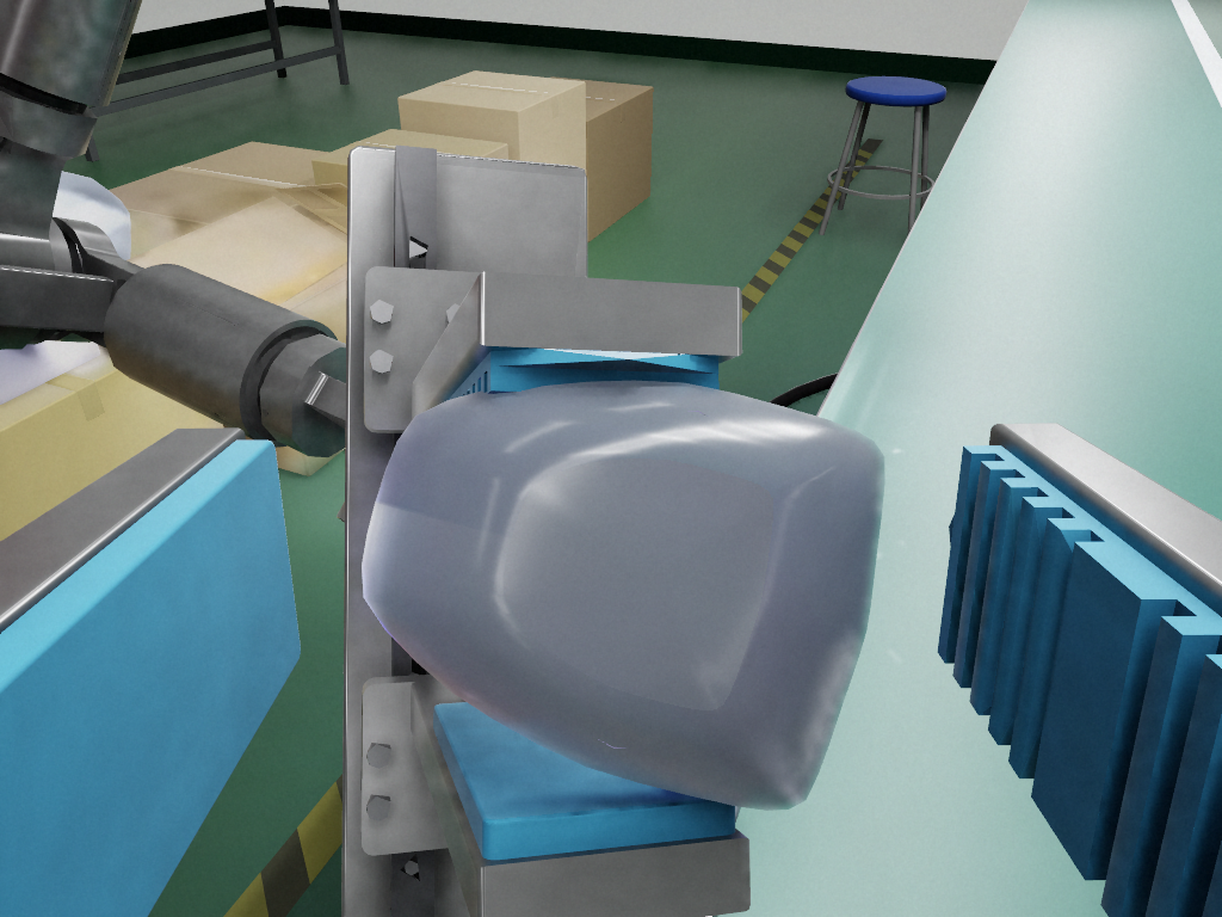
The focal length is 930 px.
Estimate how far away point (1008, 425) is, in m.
0.08
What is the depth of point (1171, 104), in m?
1.51
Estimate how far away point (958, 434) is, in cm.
65.1
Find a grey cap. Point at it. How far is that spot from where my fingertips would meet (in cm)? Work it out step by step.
Where the fingertips would meet: pixel (619, 548), depth ≈ 8.4 cm
Grey cap: pixel (680, 576), depth ≈ 6.9 cm
Ahead = object depth − fingertip depth = 6.9 − 8.4 = -1.5 cm
Right of the fingertips ≈ 0.4 cm
Down from the fingertips ≈ 0.1 cm
Distance = √(ahead² + right² + down²) = √((-1.5)² + 0.4² + 0.1²) = 1.6 cm
